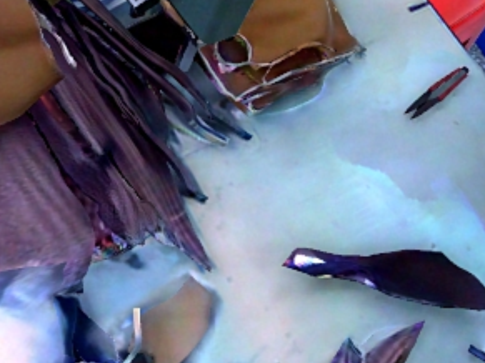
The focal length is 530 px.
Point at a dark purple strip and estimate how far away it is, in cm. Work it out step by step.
Location: (422, 287)
Endpoints: (292, 252), (484, 287)
Size in the image = √((484 − 292)² + (287 − 252)²) = 195 px
True size ≈ 19.1 cm
Distance from the camera = focal length × true size / size in the image = 530 × 19.1 / 195 = 51.9 cm
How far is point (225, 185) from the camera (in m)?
0.55
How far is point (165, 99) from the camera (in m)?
0.58
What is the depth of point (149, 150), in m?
0.51
